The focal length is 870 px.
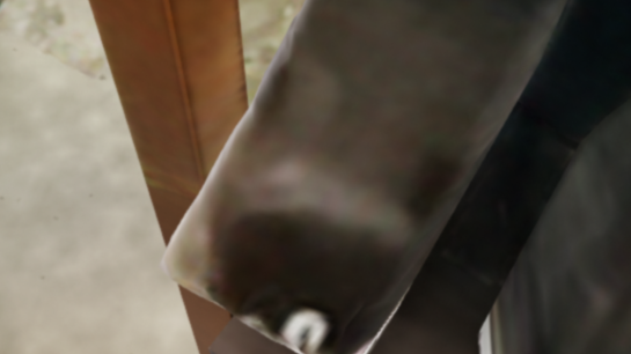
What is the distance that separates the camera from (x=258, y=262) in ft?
0.799

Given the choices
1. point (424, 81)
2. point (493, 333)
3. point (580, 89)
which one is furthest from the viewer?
point (580, 89)

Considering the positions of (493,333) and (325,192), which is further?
(493,333)

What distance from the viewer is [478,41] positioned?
0.219 m

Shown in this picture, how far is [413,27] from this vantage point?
219 millimetres

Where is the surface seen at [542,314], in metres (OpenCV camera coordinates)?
(0.072, 0.044, 0.272)

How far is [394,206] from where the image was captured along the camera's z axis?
0.235 metres

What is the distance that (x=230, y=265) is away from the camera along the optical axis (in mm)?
245

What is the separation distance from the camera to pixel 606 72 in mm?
312

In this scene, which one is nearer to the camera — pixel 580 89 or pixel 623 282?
pixel 623 282

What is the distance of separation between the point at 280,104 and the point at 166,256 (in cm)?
6.0

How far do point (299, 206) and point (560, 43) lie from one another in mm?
138

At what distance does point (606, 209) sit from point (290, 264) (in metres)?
0.105

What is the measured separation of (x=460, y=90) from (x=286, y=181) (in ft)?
0.175

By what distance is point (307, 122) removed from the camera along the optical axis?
235 mm

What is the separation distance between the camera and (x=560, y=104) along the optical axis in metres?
0.348

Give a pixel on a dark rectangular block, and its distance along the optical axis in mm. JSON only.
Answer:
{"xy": [323, 271], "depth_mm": 239}

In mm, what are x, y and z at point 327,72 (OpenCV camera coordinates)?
(3, -28, 230)
